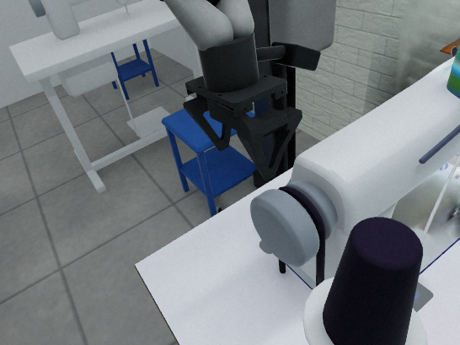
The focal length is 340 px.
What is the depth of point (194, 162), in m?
1.691
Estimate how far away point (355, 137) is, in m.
0.405
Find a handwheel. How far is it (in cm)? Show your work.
Location: (290, 245)
Edge pixels: (260, 194), (310, 259)
Apparent size = sqrt((310 - 260)**2 + (259 - 194)**2) = 82 px
True size ~ 8.7 cm
Distance = focal length * true size / apparent size = 340 * 8.7 / 82 = 36.1 cm
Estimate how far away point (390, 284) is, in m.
0.192
